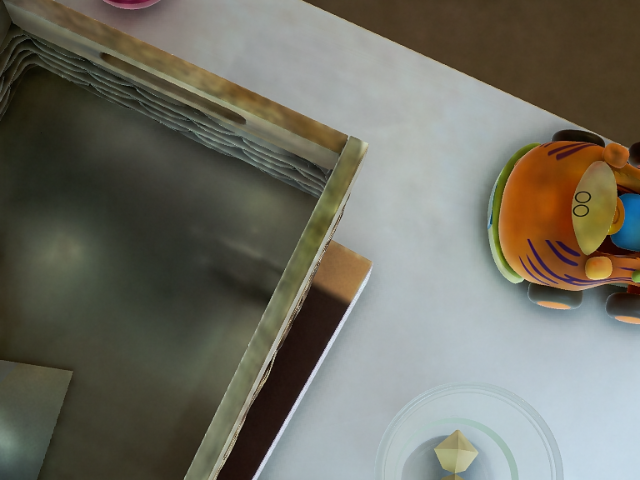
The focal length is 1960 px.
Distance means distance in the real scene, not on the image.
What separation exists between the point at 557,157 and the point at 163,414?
24.6 centimetres

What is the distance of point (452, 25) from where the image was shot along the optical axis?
2.228 meters

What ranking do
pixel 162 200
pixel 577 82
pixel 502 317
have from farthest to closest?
pixel 577 82 → pixel 502 317 → pixel 162 200

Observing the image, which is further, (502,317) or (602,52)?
(602,52)

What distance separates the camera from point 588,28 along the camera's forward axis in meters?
2.231

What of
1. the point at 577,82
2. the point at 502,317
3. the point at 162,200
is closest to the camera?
the point at 162,200

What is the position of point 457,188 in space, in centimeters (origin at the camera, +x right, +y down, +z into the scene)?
(7.6, -2.8, 108.3)

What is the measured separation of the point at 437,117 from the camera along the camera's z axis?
42.91 inches

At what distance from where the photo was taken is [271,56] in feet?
3.589

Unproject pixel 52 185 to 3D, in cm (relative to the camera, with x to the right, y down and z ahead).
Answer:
(-13.8, -2.8, 100.5)

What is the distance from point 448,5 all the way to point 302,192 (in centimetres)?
125.6

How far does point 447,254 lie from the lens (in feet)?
3.531

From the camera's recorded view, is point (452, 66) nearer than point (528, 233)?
No

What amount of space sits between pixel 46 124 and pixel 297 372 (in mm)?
182

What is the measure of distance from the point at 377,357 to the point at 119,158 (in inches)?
7.11

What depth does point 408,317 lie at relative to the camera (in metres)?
1.070

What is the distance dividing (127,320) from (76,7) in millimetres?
203

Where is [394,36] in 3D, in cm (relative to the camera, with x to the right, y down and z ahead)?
(8.5, -23.2, 222.4)

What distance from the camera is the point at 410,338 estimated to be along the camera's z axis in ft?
3.503

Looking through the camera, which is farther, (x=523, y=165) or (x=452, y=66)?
(x=452, y=66)

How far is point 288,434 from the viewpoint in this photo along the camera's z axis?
41.61 inches

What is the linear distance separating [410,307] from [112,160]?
18.5 centimetres

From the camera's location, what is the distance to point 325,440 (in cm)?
105.7
